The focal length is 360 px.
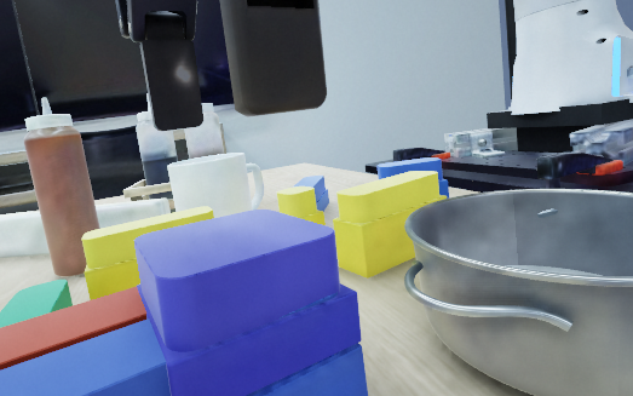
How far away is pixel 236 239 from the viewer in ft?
0.40

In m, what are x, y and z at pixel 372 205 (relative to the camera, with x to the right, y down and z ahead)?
(0.036, 0.004, 0.261)

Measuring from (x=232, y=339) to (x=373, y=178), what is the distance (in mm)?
553

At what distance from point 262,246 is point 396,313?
0.436 ft

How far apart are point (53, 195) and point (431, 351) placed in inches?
12.82

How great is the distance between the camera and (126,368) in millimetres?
90

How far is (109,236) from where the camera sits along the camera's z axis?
0.23 meters

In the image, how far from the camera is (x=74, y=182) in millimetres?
309

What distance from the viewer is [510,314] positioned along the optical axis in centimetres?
13.1

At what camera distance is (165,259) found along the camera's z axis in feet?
0.34

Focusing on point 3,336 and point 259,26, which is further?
point 3,336

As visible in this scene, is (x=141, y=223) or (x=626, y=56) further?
(x=626, y=56)

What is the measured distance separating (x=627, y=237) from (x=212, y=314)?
21.4 centimetres

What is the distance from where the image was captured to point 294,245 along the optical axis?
0.11 metres

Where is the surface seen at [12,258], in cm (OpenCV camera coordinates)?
(-37.6, 7.6, 39.8)

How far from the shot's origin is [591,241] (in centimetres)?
22.0

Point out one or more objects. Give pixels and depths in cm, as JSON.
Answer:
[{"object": "red brown sauce bottle", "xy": [73, 198], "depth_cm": 30.9}, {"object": "dark purple blue block", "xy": [235, 313], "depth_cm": 10.0}, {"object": "metal pot", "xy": [533, 325], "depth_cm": 13.8}]

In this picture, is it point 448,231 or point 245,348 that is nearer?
point 245,348
